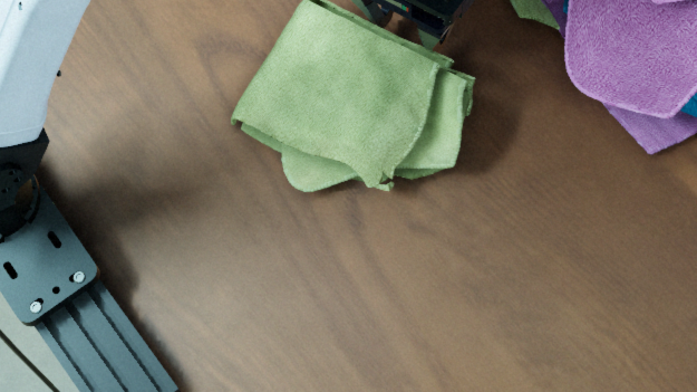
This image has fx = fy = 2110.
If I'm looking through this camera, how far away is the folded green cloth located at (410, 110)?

1.57 metres.

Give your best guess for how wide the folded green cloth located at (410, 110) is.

0.17 metres.

